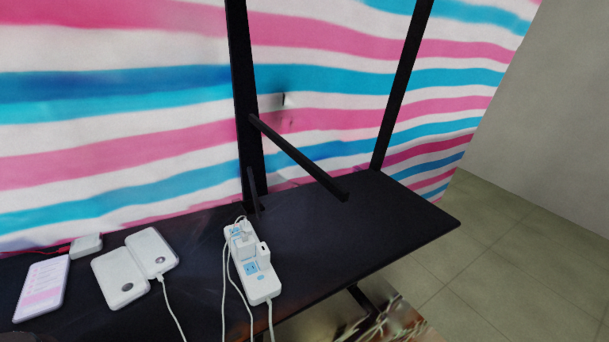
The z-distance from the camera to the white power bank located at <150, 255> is 56.7 cm.
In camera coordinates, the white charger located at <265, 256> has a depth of 53.6 cm.
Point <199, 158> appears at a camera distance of 66.6 cm.
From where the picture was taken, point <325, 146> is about 98.5 cm away.
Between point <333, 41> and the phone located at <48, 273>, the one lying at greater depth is point <333, 41>.
